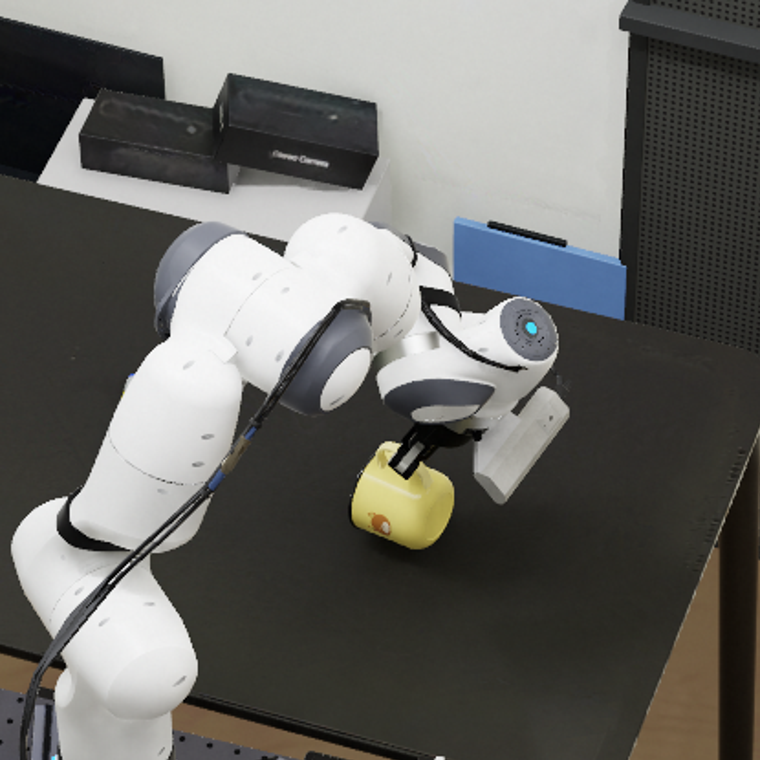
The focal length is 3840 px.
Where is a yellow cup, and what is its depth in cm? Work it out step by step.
Position in the image: (431, 497)
Edges: (357, 476), (448, 521)
Span in pixels = √((448 − 357)² + (521 − 476)²) = 102 px
Actual span ≈ 11.5 cm
Distance = focal length × actual span ÷ span in pixels = 3840 × 11.5 ÷ 102 = 432.9 cm
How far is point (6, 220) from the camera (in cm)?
458.9
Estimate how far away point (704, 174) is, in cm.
475.6
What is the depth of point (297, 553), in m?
4.198
